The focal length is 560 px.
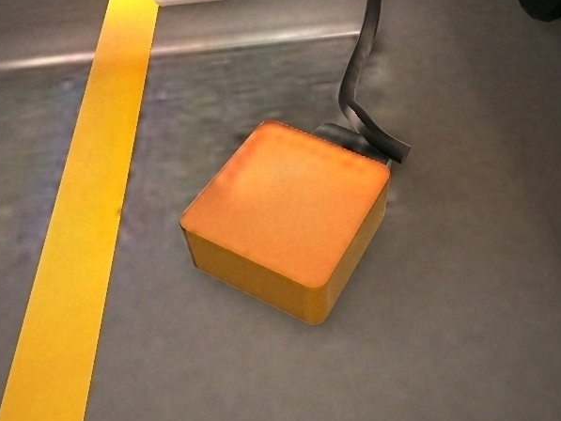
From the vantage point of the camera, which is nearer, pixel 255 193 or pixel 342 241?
pixel 342 241

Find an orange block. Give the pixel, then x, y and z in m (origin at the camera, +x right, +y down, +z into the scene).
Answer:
(322, 222), at (0.022, 0.006, 0.288)

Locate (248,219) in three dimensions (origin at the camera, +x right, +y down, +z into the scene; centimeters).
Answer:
(-1.7, 0.5, 29.2)

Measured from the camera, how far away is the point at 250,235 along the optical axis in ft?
0.94

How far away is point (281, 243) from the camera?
0.925 ft

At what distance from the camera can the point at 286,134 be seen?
32.6 centimetres

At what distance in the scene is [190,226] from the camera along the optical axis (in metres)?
0.29

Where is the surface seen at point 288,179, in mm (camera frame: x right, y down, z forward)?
(5, -17, 306)

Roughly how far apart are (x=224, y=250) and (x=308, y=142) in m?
0.08

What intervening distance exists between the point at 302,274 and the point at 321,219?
0.112 feet

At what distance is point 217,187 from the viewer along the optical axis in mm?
305

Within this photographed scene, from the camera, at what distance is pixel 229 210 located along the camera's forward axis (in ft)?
0.97

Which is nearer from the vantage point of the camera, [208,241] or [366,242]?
[208,241]

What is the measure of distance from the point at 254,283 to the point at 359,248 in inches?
2.38

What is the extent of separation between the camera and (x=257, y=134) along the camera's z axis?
12.88 inches

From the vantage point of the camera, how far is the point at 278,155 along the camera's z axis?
0.32 m

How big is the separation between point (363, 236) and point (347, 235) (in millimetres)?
23
